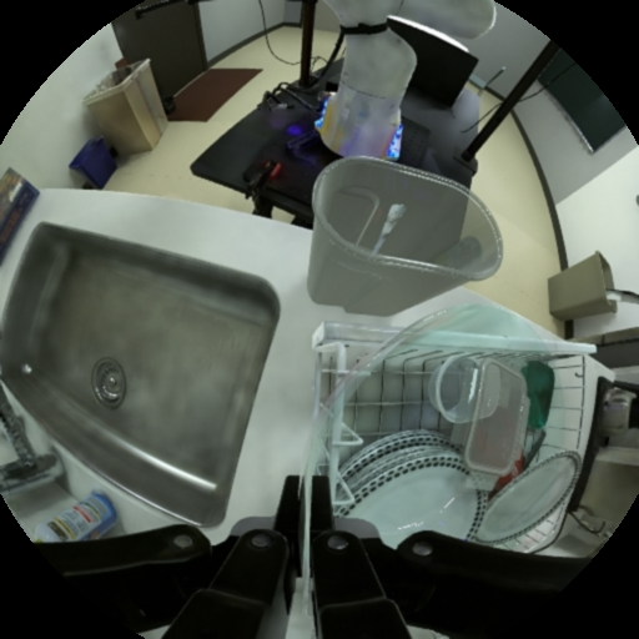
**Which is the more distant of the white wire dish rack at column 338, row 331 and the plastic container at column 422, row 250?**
the plastic container

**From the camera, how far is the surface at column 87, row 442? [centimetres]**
31.8cm

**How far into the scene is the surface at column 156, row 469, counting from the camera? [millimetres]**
371mm

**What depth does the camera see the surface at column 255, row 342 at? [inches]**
18.4in

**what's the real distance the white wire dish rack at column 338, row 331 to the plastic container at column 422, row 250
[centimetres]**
17.0cm

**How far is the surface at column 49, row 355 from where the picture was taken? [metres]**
0.386m

